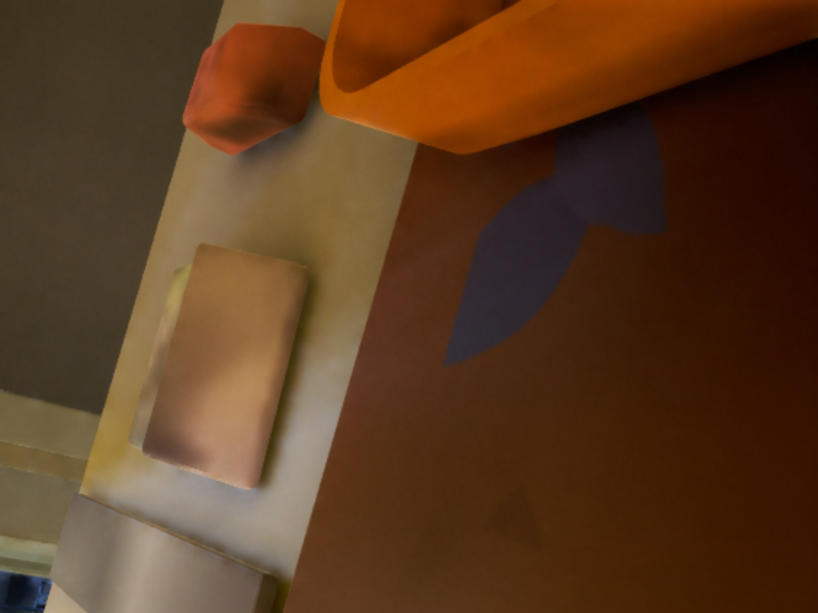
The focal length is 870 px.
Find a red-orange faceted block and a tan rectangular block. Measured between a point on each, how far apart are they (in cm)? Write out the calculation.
Red-orange faceted block: at (276, 82), depth ~ 22.4 cm
Tan rectangular block: at (239, 339), depth ~ 19.2 cm
Offset across the image ~ 6.7 cm
Depth offset = 22.4 - 19.2 = 3.2 cm
Total distance = sqrt(offset across the image**2 + depth offset**2) = sqrt(6.7**2 + 3.2**2) = 7.4 cm
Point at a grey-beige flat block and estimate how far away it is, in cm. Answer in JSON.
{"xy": [228, 602], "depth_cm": 17.2}
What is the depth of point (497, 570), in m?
0.099
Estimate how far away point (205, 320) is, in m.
0.196
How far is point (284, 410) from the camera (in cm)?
18.7
